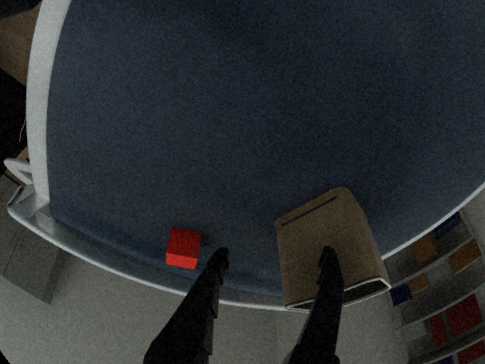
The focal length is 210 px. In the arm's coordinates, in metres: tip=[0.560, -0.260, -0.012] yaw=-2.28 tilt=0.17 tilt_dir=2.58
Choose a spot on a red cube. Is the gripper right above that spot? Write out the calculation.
Red cube: pixel (178, 244)
Where the gripper would land: (249, 183)
Gap right in the image ≈ -0.066 m
Gap up in the image ≈ -0.059 m
Image right, in the arm's axes = (cos(yaw), sin(yaw)) = (cos(-2.28), sin(-2.28)) = (-0.651, -0.759)
Image up, in the arm's axes = (-sin(yaw), cos(yaw)) = (0.759, -0.651)
Move = gap right * image right + gap up * image up = -0.066 * (-0.651, -0.759) + (-0.059) * (0.759, -0.651) = (-0.002, 0.089) m
Target = tip + move = (0.560, -0.260) + (-0.002, 0.089) = (0.558, -0.171) m
Distance to move = sqrt((-0.002)^2 + 0.089^2) = 0.089 m
Lined up (within 0.02 m)? 0.089 >= 0.02, so no
